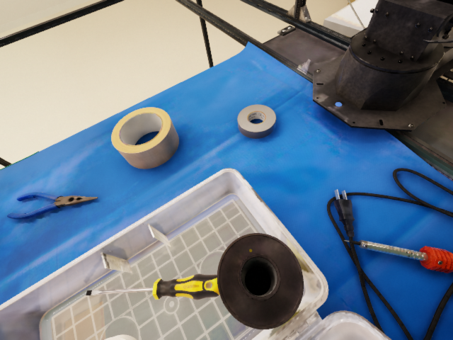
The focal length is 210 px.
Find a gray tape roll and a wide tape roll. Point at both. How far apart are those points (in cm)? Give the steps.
Gray tape roll: at (247, 129), depth ≈ 38.1 cm
Wide tape roll: at (136, 120), depth ≈ 40.0 cm
Gap in the image plane ≈ 21.3 cm
Depth gap = 40.0 - 38.1 = 1.9 cm
Total distance = √(gap in the image plane² + depth gap²) = √(21.3² + 1.9²) = 21.4 cm
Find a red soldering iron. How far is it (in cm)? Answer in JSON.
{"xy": [438, 262], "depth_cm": 23.4}
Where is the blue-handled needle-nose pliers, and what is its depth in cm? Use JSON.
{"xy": [69, 200], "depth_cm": 36.0}
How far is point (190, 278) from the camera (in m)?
0.255
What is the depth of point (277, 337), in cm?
17.8
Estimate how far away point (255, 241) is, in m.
0.209
